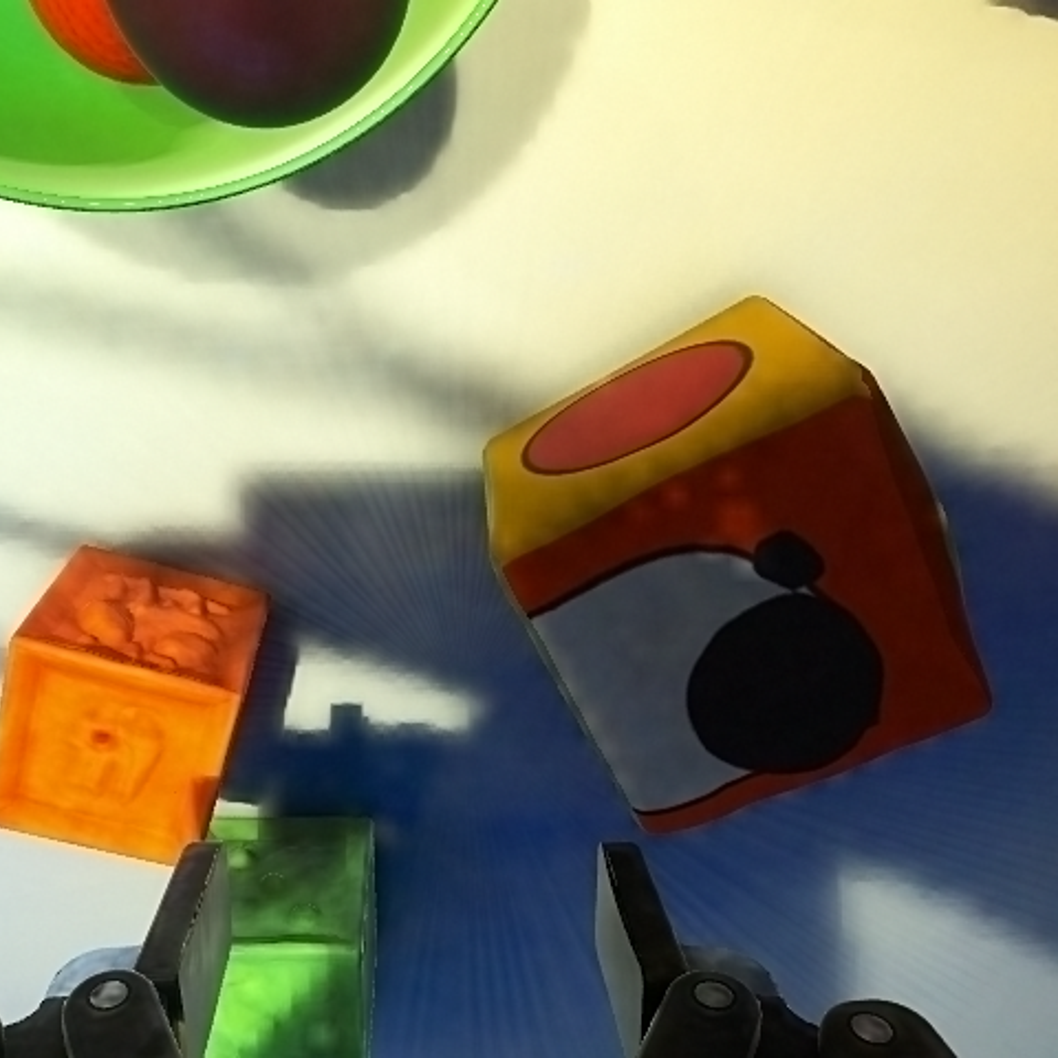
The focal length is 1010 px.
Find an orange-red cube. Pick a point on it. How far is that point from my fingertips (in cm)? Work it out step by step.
Where the fingertips would meet: pixel (413, 869), depth ≈ 18.5 cm
Orange-red cube: pixel (170, 653), depth ≈ 24.2 cm
Forward = object depth - fingertip depth = 24.2 - 18.5 = 5.7 cm
Right of the fingertips ≈ -5.8 cm
Down from the fingertips ≈ -3.2 cm
Total distance = √(forward² + right² + down²) = √(5.7² + (-5.8)² + (-3.2)²) = 8.7 cm
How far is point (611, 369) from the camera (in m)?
0.259
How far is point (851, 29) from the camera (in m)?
0.229
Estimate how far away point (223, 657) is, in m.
0.250
